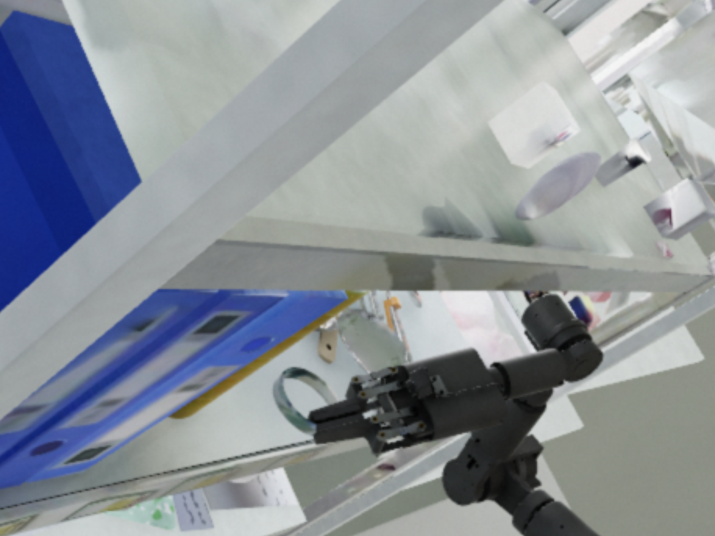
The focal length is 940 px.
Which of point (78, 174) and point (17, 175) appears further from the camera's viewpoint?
point (78, 174)

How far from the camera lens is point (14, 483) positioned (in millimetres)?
811

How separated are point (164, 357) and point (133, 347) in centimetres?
4.5

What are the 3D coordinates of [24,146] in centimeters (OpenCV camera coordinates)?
(-19.9, -7.3, 57.2)

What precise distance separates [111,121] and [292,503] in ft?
4.18

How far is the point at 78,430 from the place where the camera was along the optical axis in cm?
76.0

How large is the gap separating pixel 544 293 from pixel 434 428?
44.90 inches

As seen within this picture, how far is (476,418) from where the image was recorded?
40.54 inches

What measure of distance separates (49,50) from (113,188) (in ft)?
0.37

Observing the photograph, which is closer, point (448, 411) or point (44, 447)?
point (44, 447)

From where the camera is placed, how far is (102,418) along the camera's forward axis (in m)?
0.76

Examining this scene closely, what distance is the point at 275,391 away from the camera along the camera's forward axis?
3.303 feet

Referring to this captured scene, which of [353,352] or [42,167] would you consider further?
[353,352]

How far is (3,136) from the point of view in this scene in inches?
22.29

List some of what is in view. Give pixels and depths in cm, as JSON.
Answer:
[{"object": "grey cylinder", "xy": [628, 158], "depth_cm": 112.9}, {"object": "grey carton", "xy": [681, 221], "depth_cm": 123.9}, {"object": "white cube", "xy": [548, 114], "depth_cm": 89.8}, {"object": "tape roll", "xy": [288, 410], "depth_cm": 99.0}]

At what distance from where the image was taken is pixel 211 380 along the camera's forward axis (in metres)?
0.80

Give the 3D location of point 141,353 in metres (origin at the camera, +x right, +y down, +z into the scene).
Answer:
(-0.154, 0.061, 0.681)

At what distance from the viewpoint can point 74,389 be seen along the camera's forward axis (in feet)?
2.21
